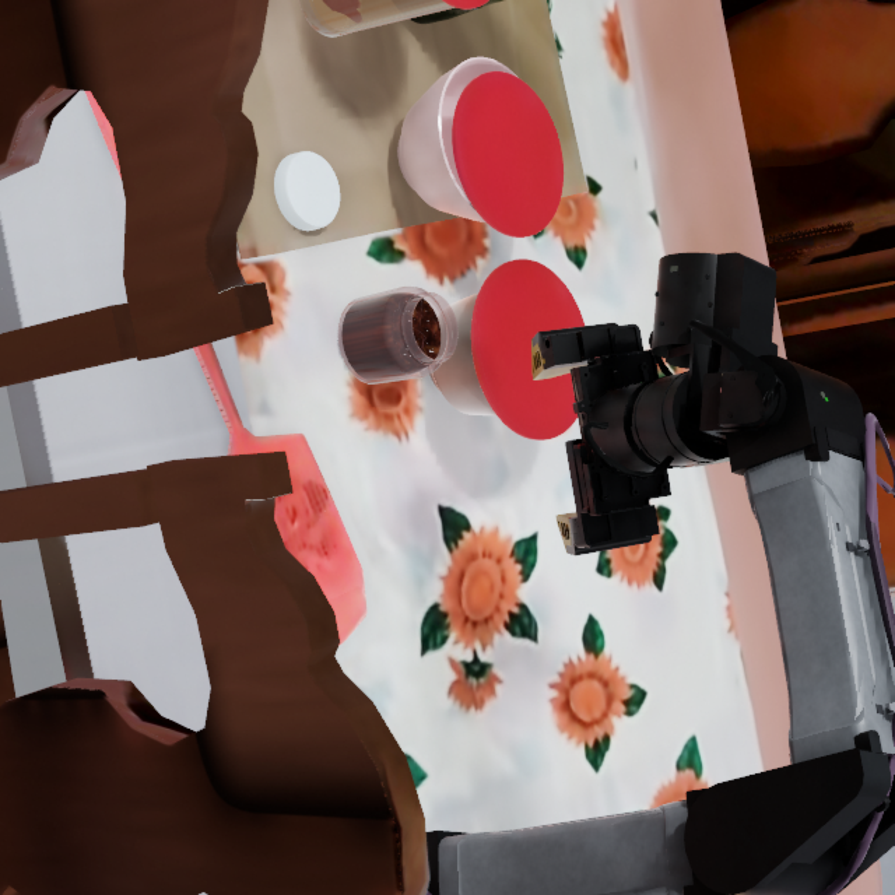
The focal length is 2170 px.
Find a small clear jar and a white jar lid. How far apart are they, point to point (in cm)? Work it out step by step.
Small clear jar: pixel (381, 329), depth ≈ 154.7 cm
White jar lid: pixel (318, 182), depth ≈ 156.6 cm
Gap across the image ≈ 11.6 cm
Depth gap = 156.6 − 154.7 = 1.9 cm
Straight-line distance = √(gap across the image² + depth gap²) = √(11.6² + 1.9²) = 11.8 cm
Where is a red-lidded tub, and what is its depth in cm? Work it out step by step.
Position in the image: (495, 157)
Edge pixels: (487, 73), (528, 236)
Apparent size = √((528 − 487)² + (236 − 73)²) = 168 px
True size ≈ 12.5 cm
Distance from the camera = focal length × true size ÷ apparent size = 2170 × 12.5 ÷ 168 = 161.5 cm
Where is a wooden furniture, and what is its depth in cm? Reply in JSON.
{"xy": [807, 313], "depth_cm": 207.1}
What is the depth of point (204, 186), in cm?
115.4
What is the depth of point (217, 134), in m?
1.14
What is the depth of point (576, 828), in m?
1.32
